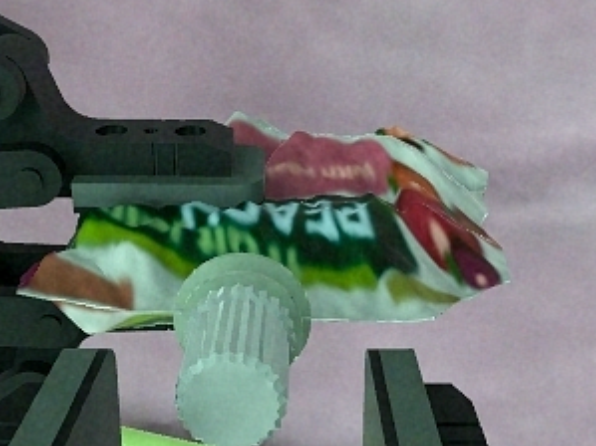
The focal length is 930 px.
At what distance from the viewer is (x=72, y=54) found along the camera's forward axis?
1.089 feet

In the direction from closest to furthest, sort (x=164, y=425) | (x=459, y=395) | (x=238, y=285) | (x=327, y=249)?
(x=459, y=395) < (x=238, y=285) < (x=327, y=249) < (x=164, y=425)

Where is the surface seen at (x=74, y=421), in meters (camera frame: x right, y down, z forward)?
(-0.027, 0.024, 0.115)

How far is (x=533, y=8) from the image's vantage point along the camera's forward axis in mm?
273

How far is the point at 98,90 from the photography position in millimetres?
333

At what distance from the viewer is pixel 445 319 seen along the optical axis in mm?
313

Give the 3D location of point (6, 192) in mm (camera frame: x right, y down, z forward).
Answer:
(-57, -6, 181)

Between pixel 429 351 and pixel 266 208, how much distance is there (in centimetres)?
15.0

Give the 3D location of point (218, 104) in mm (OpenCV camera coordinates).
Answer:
(-27, -41, 318)

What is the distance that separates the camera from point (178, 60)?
0.318m

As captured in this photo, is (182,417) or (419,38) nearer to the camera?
(182,417)

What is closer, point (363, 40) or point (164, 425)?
point (363, 40)

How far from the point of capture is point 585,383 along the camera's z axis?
302 mm

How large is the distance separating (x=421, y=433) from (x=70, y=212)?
0.861 ft

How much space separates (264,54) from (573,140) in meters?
0.102

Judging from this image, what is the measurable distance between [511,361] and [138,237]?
17.5 cm

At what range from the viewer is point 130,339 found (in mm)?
361

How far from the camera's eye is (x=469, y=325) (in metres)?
0.310

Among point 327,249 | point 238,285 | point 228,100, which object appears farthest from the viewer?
point 228,100

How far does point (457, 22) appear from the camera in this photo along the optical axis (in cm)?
28.2

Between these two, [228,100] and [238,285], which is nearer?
[238,285]

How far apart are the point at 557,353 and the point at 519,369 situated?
14 mm

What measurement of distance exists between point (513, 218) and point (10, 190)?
164 millimetres
